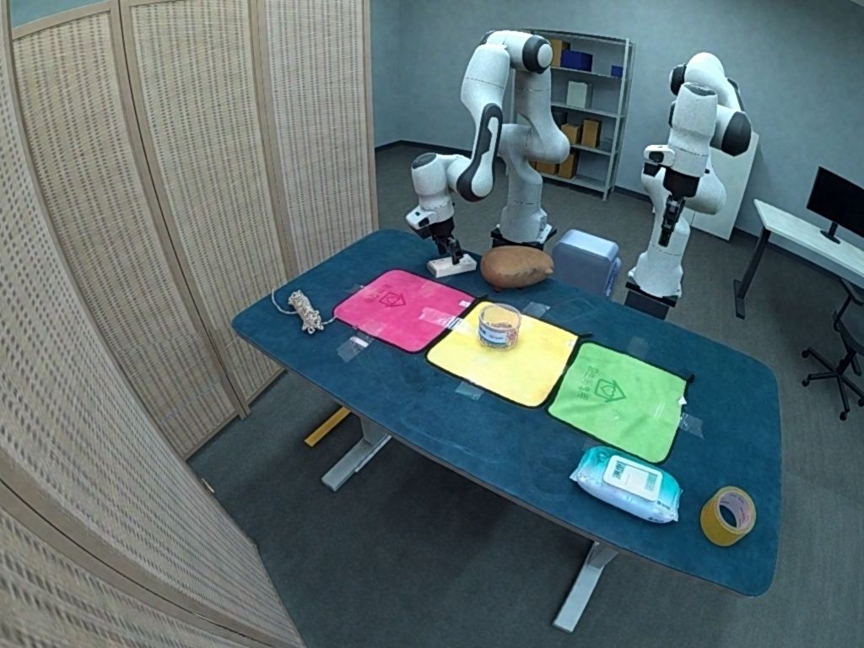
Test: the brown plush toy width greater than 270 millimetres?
no
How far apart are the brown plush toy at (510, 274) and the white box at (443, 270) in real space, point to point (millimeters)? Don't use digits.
two hundred ten millimetres
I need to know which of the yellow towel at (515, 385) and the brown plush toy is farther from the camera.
the brown plush toy
